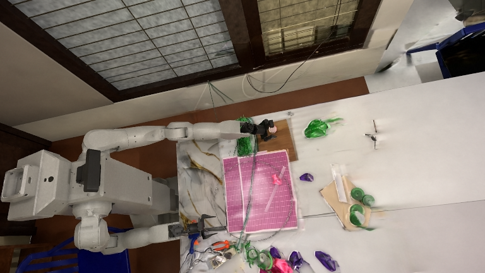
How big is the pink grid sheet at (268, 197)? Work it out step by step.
Actual span: about 48.5 cm
Opposite edges: (264, 152), (271, 231)
Span in the image = sqrt((271 - 264)^2 + (231 - 152)^2) = 79 px
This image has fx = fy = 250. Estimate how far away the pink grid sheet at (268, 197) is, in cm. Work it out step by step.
Depth = focal length * actual span / span in the image = 250 * 48.5 / 79 = 153.5 cm
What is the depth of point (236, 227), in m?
1.549
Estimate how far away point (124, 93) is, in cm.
224.6
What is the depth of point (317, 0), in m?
1.641
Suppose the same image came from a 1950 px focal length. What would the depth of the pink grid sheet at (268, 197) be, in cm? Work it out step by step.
Depth = focal length * actual span / span in the image = 1950 * 48.5 / 79 = 1197.2 cm
